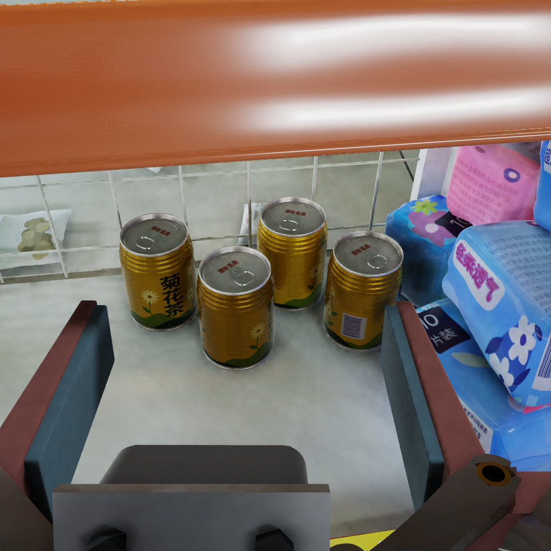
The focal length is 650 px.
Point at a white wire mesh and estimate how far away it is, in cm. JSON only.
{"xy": [96, 181], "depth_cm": 57.3}
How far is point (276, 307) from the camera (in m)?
0.608
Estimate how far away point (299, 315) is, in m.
0.606
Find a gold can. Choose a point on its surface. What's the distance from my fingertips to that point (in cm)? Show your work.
Where the fingertips would meet: pixel (248, 309), depth ≈ 19.5 cm
Gold can: pixel (291, 251), depth ≈ 55.8 cm
Ahead = object depth − fingertip depth = 55.8 − 19.5 = 36.3 cm
Right of the fingertips ≈ 2.2 cm
Down from the fingertips ≈ -3.1 cm
Total distance = √(ahead² + right² + down²) = √(36.3² + 2.2² + (-3.1)²) = 36.5 cm
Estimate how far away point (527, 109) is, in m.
0.190
